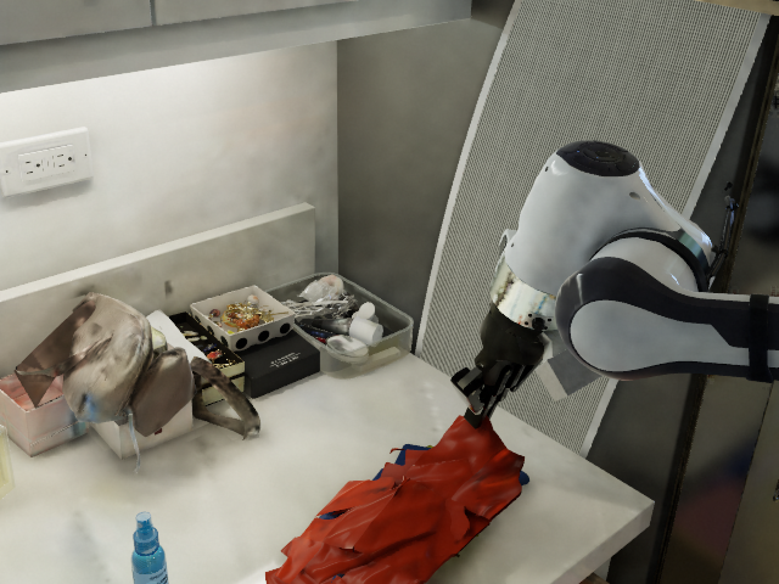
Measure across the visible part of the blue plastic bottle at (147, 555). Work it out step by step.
Actual size ≈ 3.1 cm
Opposite edges: (130, 558), (165, 554)
Size in the image = sqrt((165 - 130)^2 + (558 - 554)^2) = 35 px
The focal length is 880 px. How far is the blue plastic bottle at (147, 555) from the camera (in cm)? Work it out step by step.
Distance = focal length * actual size / size in the image = 880 * 3.1 / 35 = 77.9 cm
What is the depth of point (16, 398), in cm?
108.1
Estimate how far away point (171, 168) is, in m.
1.167
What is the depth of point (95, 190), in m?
1.104
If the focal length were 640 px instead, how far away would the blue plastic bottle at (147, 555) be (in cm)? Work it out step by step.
Distance = focal length * actual size / size in the image = 640 * 3.1 / 35 = 56.7 cm
